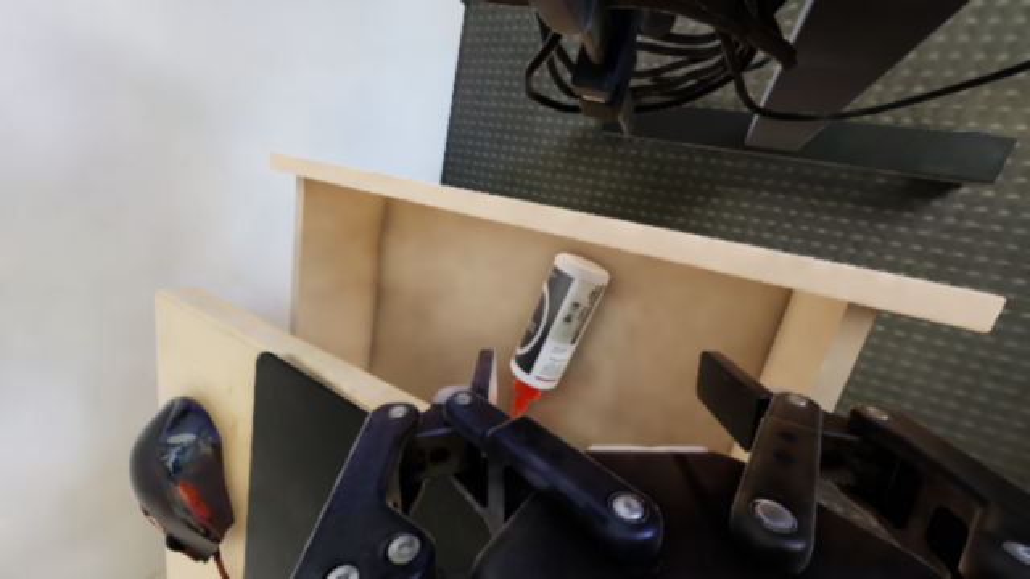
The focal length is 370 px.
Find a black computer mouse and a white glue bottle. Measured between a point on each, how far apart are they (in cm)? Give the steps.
Black computer mouse: at (182, 433), depth ≈ 25.6 cm
White glue bottle: at (543, 357), depth ≈ 27.4 cm
Gap across the image ≈ 25.8 cm
Depth gap = 27.4 - 25.6 = 1.8 cm
Straight-line distance = √(gap across the image² + depth gap²) = √(25.8² + 1.8²) = 25.9 cm
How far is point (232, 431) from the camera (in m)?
0.260
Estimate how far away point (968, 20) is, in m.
0.580
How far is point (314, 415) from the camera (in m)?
0.208
